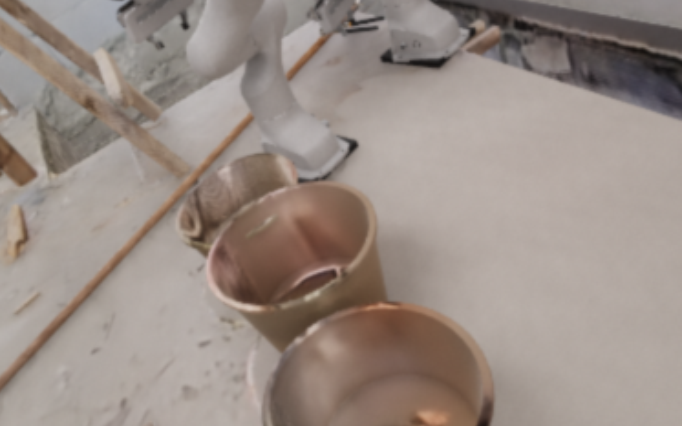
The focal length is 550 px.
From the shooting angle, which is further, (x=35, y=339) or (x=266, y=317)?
(x=35, y=339)

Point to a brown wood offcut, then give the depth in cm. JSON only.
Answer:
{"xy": [17, 218], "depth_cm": 166.3}

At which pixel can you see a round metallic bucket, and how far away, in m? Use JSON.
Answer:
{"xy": [317, 253], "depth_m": 1.053}

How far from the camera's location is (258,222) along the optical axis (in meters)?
0.992

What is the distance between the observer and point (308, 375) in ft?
2.498

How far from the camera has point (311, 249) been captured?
104.8 cm

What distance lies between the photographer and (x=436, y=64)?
4.869 ft

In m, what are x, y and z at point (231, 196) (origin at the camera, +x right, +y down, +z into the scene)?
(-0.243, -0.036, 1.206)

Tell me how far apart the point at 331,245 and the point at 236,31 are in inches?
18.41

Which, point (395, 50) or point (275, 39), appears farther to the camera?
point (395, 50)

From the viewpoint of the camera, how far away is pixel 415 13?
1.488 metres

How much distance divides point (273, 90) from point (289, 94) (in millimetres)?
53

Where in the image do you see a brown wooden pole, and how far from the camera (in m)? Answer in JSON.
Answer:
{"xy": [209, 159], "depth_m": 1.528}

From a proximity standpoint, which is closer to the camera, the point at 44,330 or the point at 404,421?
the point at 404,421

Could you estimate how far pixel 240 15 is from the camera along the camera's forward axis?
3.511 feet

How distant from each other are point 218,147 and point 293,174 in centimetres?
55.9

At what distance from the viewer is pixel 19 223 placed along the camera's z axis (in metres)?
1.632

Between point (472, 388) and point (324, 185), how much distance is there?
415 mm

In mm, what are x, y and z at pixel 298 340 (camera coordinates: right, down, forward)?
(-57, 174, 744)

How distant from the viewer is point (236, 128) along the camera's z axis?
159.7 centimetres
